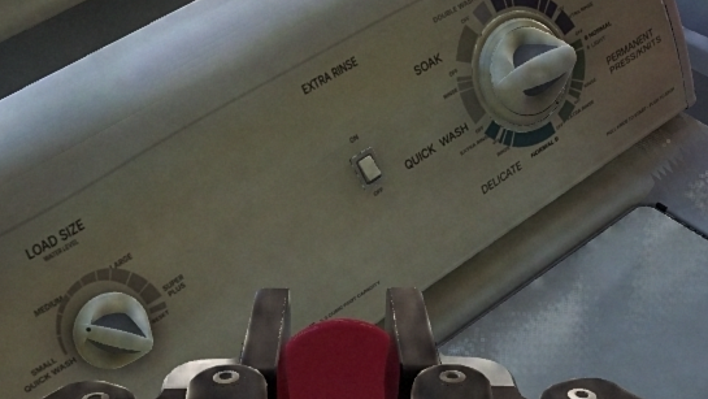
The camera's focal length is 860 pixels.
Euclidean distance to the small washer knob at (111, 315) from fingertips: 278 millimetres.
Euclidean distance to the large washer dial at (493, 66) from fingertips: 366 millimetres.
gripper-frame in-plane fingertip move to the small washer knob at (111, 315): 114 millimetres to the left / 100 millimetres down.
